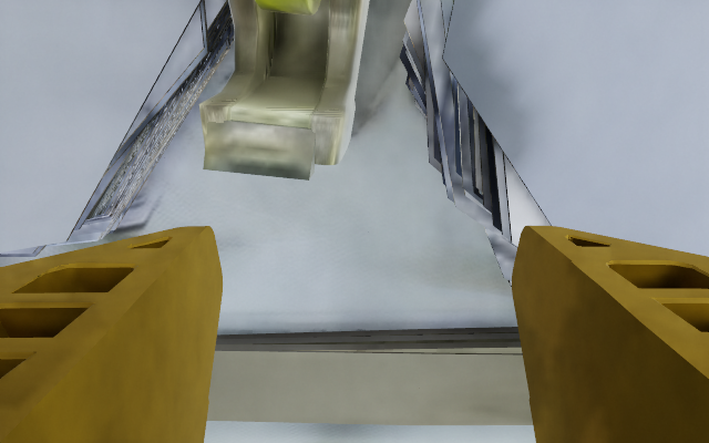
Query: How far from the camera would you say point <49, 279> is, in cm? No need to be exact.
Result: Approximately 7 cm.
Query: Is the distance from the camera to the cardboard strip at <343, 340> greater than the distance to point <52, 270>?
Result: yep
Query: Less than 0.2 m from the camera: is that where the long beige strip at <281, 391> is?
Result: nope
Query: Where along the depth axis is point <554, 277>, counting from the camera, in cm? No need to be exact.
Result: The camera is 7 cm from point <554, 277>.
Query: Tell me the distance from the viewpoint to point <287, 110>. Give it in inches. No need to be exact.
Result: The camera is 8 in from point <287, 110>.
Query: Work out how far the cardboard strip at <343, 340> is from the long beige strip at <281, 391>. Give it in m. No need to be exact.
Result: My estimate is 0.05 m.
